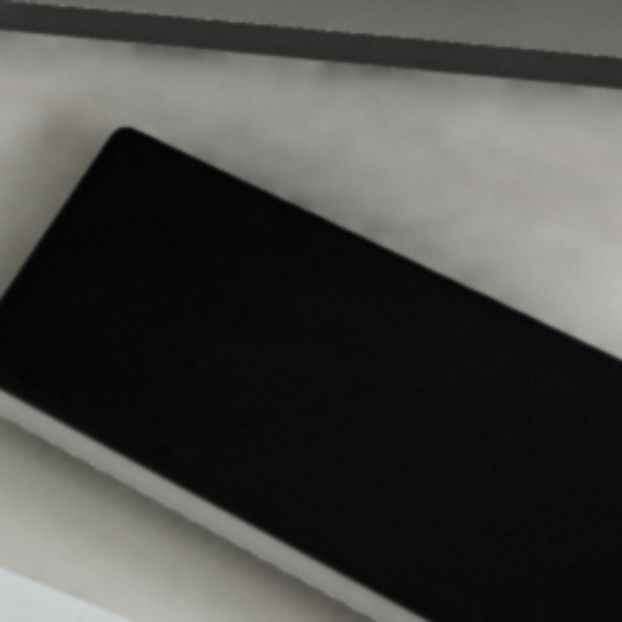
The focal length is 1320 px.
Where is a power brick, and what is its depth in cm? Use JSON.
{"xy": [526, 488], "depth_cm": 24.5}
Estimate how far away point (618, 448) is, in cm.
24.7
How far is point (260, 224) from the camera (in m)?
0.269
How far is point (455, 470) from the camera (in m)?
0.247
